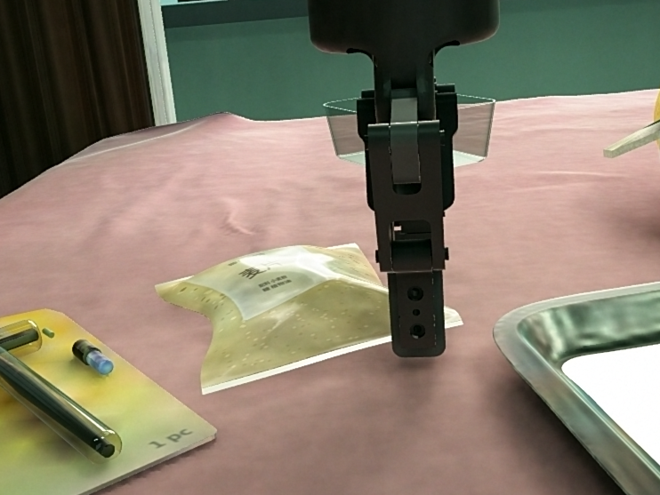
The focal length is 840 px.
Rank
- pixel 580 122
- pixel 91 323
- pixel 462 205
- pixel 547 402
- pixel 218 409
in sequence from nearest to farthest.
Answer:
pixel 547 402
pixel 218 409
pixel 91 323
pixel 462 205
pixel 580 122

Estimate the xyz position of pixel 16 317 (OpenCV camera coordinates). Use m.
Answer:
(-0.164, 0.037, 0.438)

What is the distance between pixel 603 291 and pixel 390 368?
0.10 m

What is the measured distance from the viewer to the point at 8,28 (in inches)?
38.20

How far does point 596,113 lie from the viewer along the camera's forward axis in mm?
871

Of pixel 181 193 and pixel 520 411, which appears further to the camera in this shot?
pixel 181 193

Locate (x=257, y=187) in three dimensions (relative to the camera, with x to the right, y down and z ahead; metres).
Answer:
(-0.059, -0.048, 0.678)

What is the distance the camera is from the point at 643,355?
0.34 metres

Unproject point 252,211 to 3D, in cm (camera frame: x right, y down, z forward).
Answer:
(-5.7, -2.7, 61.4)

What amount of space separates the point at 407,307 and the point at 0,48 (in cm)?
79.6

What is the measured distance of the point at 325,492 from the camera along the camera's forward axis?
0.27m

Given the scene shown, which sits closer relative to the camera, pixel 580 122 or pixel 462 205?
pixel 462 205

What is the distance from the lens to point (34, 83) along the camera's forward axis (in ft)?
3.29

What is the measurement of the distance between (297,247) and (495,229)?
5.96 inches

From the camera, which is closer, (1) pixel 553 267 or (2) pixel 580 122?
(1) pixel 553 267

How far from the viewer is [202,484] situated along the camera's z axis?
28.2cm

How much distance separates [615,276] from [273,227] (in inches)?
9.05

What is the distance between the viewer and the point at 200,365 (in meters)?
0.37

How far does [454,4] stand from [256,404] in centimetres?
16.9

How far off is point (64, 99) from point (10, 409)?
30.05 inches

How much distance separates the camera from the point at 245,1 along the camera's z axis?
222.4 cm

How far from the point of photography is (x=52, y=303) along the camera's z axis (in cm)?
46.1

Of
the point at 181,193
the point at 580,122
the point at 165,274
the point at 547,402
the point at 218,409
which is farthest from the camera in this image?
the point at 580,122
